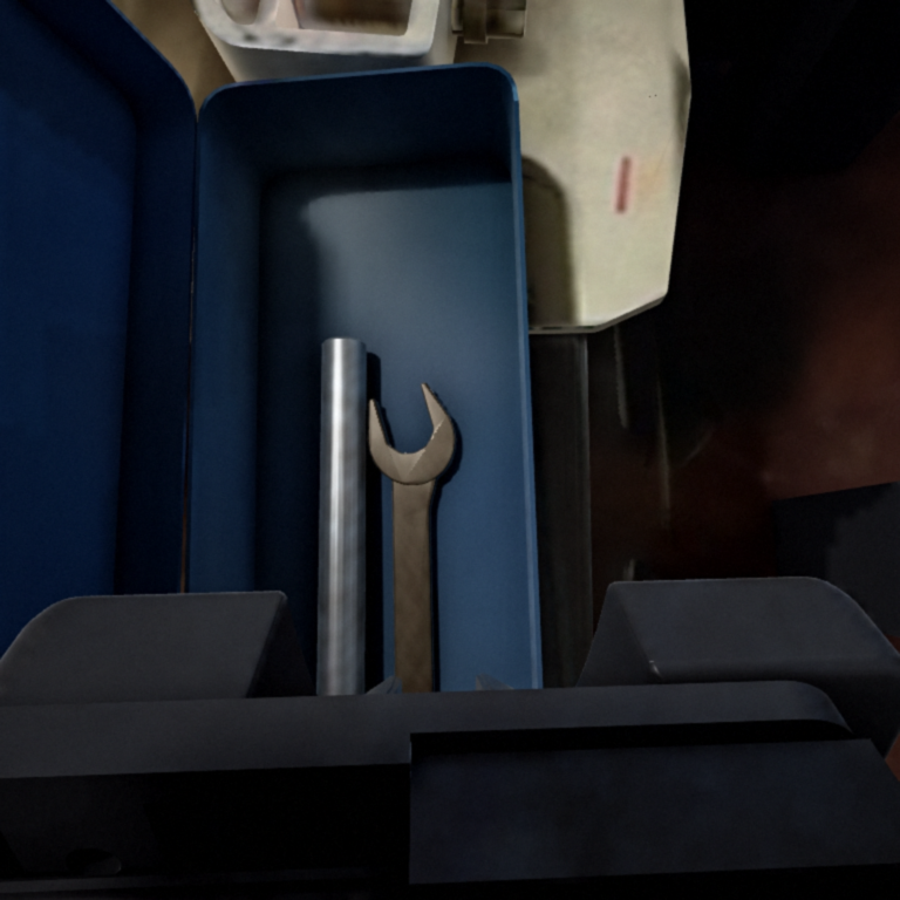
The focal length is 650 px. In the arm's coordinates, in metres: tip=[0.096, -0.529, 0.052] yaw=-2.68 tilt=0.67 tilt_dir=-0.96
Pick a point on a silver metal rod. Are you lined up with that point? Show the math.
Silver metal rod: at (338, 518)
Where the gripper would land, going straight down: (450, 663)
Offset right in the image ≈ -0.030 m
Offset up in the image ≈ 0.044 m
Image right, in the arm's axes = (cos(yaw), sin(yaw)) = (cos(-2.68), sin(-2.68)) = (-0.895, -0.445)
Image up, in the arm's axes = (-sin(yaw), cos(yaw)) = (0.445, -0.895)
Move = offset right · image right + offset up · image up = -0.030 · (-0.895, -0.445) + 0.044 · (0.445, -0.895) = (0.046, -0.026) m
New position = tip + move = (0.096, -0.529) + (0.046, -0.026) = (0.142, -0.555) m
Distance to move = √(0.046² + (-0.026)²) = 0.053 m
Lined up (within 0.02 m)? 0.053 ≥ 0.02, so no
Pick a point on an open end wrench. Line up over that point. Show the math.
Open end wrench: at (408, 557)
Where the gripper would land, going straight down: (450, 663)
Offset right in the image ≈ -0.011 m
Offset up in the image ≈ 0.031 m
Image right, in the arm's axes = (cos(yaw), sin(yaw)) = (cos(-2.68), sin(-2.68)) = (-0.895, -0.445)
Image up, in the arm's axes = (-sin(yaw), cos(yaw)) = (0.445, -0.895)
Move = offset right · image right + offset up · image up = -0.011 · (-0.895, -0.445) + 0.031 · (0.445, -0.895) = (0.024, -0.023) m
New position = tip + move = (0.096, -0.529) + (0.024, -0.023) = (0.120, -0.552) m
Distance to move = √(0.024² + (-0.023)²) = 0.033 m
Lined up before moving (within 0.02 m)? 0.033 ≥ 0.02, so no
